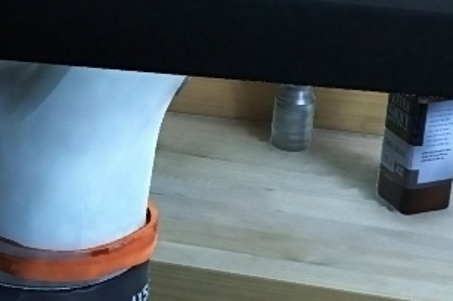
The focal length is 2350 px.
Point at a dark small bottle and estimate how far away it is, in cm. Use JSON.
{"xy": [425, 140], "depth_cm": 152.7}
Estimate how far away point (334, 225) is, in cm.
151.9
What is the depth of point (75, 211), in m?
1.199
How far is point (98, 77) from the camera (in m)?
1.161
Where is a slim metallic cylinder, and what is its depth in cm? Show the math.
Location: (285, 137)
Edge pixels: (273, 116), (312, 120)
Span in the image = sqrt((312 - 273)^2 + (120 - 116)^2) = 39 px
Physical span ≈ 2.7 cm
Depth = focal length * physical span / span in the image = 2350 * 2.7 / 39 = 162.7 cm
